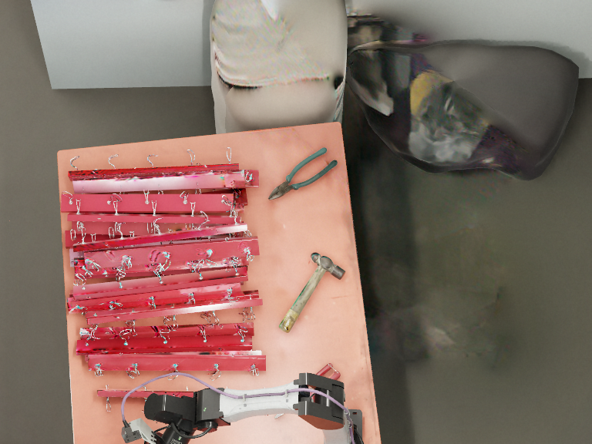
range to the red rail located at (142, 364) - 439 cm
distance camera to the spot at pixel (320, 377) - 396 cm
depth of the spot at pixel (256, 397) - 397 cm
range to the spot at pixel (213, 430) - 403 cm
